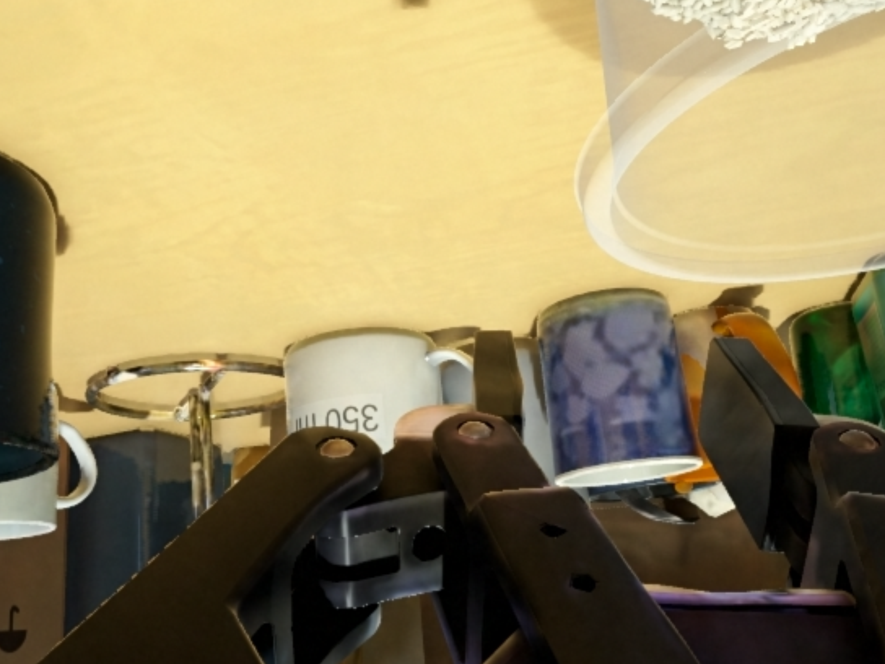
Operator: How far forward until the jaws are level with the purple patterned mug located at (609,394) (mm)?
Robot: Approx. 263 mm
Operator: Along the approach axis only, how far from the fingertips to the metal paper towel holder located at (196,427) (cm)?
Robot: Approx. 35.5 cm
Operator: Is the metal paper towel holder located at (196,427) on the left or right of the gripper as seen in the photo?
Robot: Left
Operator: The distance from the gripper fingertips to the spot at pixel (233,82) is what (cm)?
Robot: Approx. 15.3 cm
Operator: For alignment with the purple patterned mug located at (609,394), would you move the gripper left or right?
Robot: Right
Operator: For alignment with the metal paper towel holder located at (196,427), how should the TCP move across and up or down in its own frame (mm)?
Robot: Left 189 mm, then down 196 mm
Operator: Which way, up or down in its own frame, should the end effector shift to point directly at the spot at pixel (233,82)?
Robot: Up
